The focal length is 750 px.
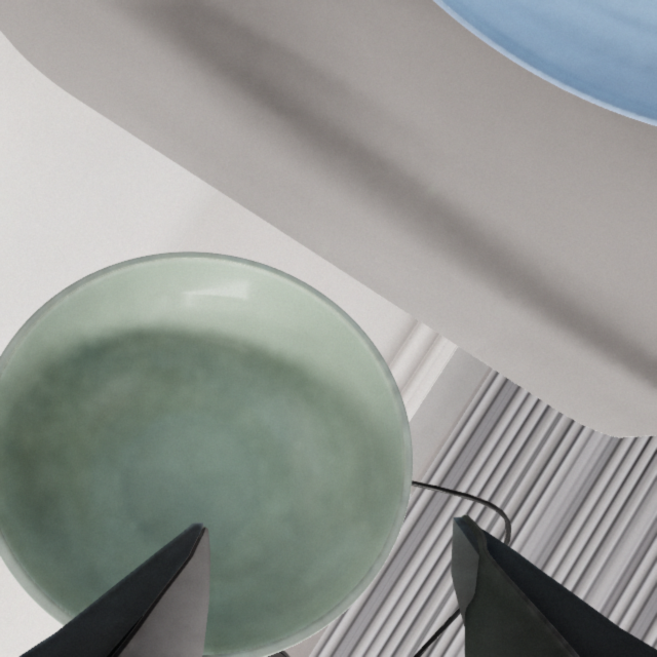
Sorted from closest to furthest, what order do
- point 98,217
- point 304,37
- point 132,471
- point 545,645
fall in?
point 545,645 → point 132,471 → point 304,37 → point 98,217

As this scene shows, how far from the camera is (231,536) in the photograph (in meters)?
0.271

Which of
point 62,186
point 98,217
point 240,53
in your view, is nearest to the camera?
point 240,53

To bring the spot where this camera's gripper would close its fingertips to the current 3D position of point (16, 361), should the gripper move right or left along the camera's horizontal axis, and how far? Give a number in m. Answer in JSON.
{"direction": "left", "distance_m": 0.098}

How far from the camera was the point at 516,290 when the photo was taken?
1.707ft

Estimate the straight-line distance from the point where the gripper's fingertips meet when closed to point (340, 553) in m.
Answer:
0.132

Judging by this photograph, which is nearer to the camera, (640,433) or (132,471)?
(132,471)

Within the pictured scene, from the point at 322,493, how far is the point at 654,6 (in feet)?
0.623

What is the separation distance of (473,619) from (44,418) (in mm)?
187

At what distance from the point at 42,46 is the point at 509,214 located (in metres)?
0.533

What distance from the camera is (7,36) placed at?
2.549ft

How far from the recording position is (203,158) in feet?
2.416

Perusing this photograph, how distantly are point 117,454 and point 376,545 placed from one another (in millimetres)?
102

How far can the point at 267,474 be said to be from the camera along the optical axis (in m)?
0.285

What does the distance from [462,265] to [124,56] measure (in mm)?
311

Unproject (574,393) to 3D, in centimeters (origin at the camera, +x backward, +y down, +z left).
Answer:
(-68.3, 6.0, -22.5)

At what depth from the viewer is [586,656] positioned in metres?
0.082

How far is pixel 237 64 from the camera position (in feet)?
1.500

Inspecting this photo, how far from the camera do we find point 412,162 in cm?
43.1

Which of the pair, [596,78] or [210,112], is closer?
[596,78]

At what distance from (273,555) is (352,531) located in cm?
3.2

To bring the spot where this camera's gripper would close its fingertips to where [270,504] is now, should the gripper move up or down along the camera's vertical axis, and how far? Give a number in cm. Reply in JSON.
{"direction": "down", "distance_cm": 2.8}

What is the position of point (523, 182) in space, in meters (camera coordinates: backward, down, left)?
(-0.369, -0.072, -0.096)

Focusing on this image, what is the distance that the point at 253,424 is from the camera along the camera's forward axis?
292 mm

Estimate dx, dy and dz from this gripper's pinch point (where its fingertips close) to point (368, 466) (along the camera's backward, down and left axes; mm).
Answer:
(-141, 11, -13)

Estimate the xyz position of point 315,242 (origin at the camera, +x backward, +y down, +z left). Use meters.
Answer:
(-0.771, -0.089, 0.013)

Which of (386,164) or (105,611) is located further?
(386,164)
